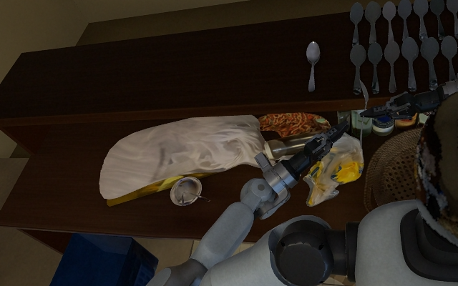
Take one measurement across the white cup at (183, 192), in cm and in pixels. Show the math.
Actual span: about 12.9 cm
Endpoints: (173, 203), (197, 179)
Span in the image = sqrt((197 - 173)^2 + (203 - 179)^2) = 34 px
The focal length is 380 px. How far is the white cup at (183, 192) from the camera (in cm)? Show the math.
Depth = focal length * actual span / span in the image = 380 * 12.9 / 34 = 144.2 cm
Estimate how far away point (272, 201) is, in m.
0.98
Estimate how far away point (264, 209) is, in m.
0.96
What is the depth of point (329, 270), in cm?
62.5
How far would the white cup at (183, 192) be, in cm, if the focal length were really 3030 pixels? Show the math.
Depth = focal length * actual span / span in the image = 3030 * 12.9 / 34 = 1149.6 cm
